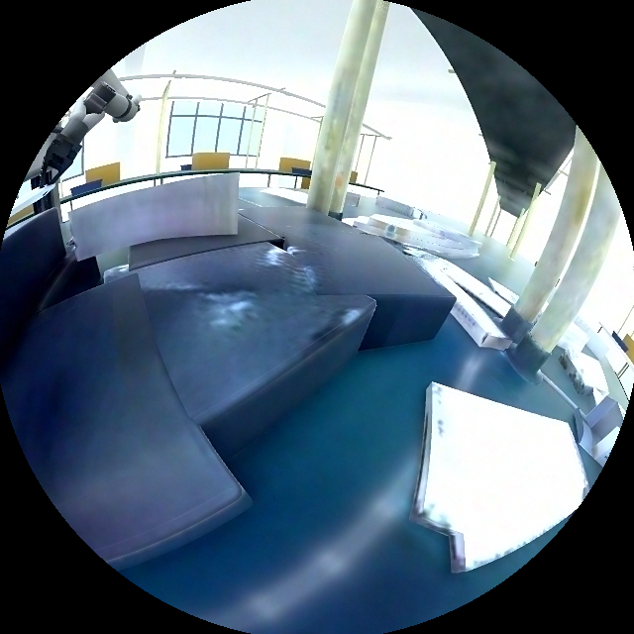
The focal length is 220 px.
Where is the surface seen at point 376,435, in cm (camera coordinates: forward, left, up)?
(8.2, -2.5, -4.9)

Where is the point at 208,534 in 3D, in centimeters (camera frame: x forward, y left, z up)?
(4.0, 3.4, -6.8)

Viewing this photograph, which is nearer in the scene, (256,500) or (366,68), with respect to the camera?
(256,500)

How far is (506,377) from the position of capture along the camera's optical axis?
0.12 metres

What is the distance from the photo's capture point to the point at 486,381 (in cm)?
11.6

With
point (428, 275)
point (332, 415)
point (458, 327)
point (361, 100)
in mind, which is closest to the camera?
point (332, 415)

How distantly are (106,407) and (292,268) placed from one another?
9.1 cm

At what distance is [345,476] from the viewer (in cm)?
6.6

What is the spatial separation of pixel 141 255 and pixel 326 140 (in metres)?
0.21

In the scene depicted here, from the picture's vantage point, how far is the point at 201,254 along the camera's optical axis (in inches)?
3.98

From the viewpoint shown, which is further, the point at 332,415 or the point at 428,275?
the point at 428,275

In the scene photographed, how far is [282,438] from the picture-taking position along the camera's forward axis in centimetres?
7.5

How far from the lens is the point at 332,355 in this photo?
8.3 centimetres

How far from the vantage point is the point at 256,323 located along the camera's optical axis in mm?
69

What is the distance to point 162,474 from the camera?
0.03 m

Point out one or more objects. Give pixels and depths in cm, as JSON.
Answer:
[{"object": "black box", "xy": [392, 284], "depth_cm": 11.0}]

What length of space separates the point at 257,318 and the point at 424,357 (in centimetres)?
10.5

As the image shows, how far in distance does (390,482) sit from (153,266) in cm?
13.8
